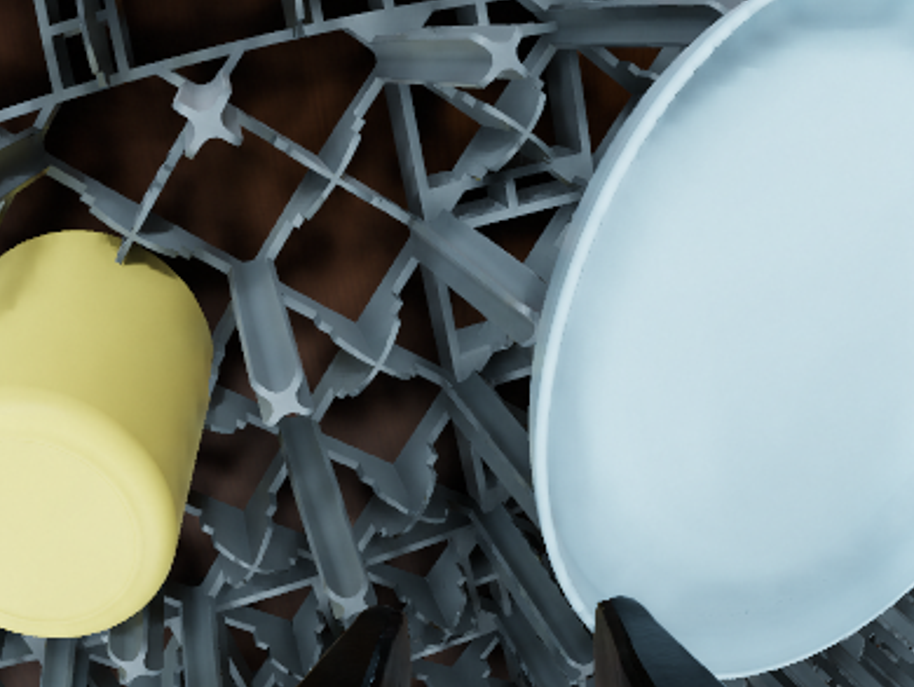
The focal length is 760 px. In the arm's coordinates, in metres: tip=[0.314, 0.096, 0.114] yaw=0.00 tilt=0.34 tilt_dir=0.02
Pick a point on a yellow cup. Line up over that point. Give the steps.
Yellow cup: pixel (33, 446)
Spot straight below the gripper: (313, 282)
Gap right in the picture: about -0.065 m
Gap up in the picture: about 0.010 m (as if seen from straight overhead; perspective puts the point's pixel below the landing spot)
Picture right, in the arm's axes = (cos(yaw), sin(yaw)) = (cos(0.00), sin(0.00)) = (1.000, 0.000)
Picture up, in the arm's axes = (-sin(yaw), cos(yaw)) = (0.000, 1.000)
Move = gap right * picture right + gap up * picture up = -0.065 * (1.000, 0.000) + 0.010 * (0.000, 1.000) = (-0.065, 0.010) m
New position = tip + move = (0.314, 0.096) + (-0.065, 0.010) = (0.249, 0.106) m
Distance to move = sqrt((-0.065)^2 + 0.010^2) = 0.066 m
Lined up before moving (within 0.02 m)? 0.066 >= 0.02, so no
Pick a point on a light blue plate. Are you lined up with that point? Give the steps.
Light blue plate: pixel (887, 127)
Spot straight below the gripper: (313, 282)
Gap right in the picture: about 0.126 m
Gap up in the picture: about 0.054 m
Picture right, in the arm's axes = (cos(yaw), sin(yaw)) = (cos(0.00), sin(0.00)) = (1.000, 0.000)
Picture up, in the arm's axes = (-sin(yaw), cos(yaw)) = (0.000, 1.000)
Move = gap right * picture right + gap up * picture up = 0.126 * (1.000, 0.000) + 0.054 * (0.000, 1.000) = (0.126, 0.054) m
New position = tip + move = (0.314, 0.096) + (0.126, 0.054) = (0.440, 0.150) m
Distance to move = sqrt(0.126^2 + 0.054^2) = 0.137 m
Lined up (within 0.02 m)? 0.137 >= 0.02, so no
